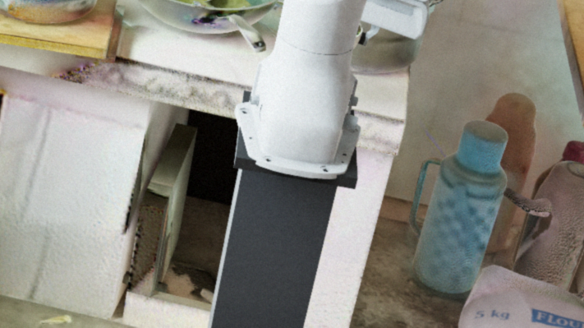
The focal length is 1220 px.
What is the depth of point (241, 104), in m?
1.80
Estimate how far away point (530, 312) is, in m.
2.61
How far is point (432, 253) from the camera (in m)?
2.84
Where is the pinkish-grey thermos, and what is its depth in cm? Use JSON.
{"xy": [558, 218], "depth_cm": 270.4}
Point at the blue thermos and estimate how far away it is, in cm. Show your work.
Position in the image: (436, 265)
Opposite edges: (429, 287), (480, 120)
Apparent size = √((480 - 429)² + (287 - 120)²) = 175 px
Real size ≈ 42.0 cm
Depth = focal length · real size / apparent size = 1220 · 42.0 / 175 = 292.8 cm
